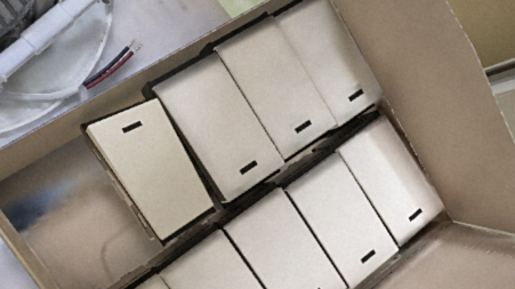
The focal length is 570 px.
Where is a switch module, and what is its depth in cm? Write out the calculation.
Pixel: (270, 50)
Opposite edges: (233, 30), (311, 146)
Apparent size = √((311 - 233)² + (146 - 30)²) = 140 px
Real size ≈ 4.2 cm
Depth = focal length × real size / apparent size = 570 × 4.2 / 140 = 17.1 cm
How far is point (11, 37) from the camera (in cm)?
19.3
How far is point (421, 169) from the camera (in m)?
0.196
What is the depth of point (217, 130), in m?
0.167
